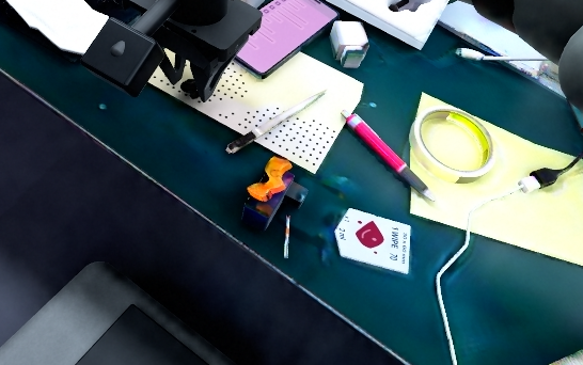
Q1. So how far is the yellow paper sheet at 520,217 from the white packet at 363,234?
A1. 0.178 m.

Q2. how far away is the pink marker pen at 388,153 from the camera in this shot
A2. 0.456 m.

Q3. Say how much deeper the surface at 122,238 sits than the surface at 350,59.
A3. 0.615 m.

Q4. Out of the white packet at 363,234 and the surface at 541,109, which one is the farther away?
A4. The surface at 541,109.

